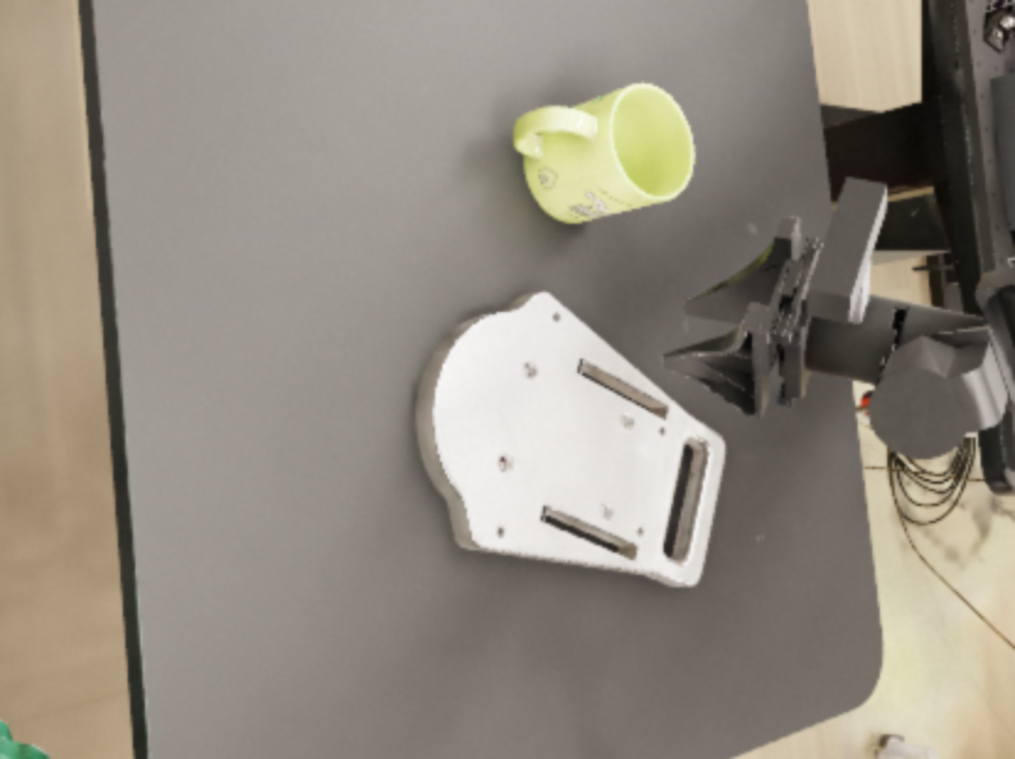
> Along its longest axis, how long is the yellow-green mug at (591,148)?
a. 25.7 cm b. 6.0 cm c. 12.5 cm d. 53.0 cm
c.
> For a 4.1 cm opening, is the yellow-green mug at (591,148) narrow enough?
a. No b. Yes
a.
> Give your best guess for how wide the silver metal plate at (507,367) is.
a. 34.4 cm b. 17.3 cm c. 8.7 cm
b.
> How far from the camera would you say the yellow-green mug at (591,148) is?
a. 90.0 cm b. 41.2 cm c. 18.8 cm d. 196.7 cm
a.
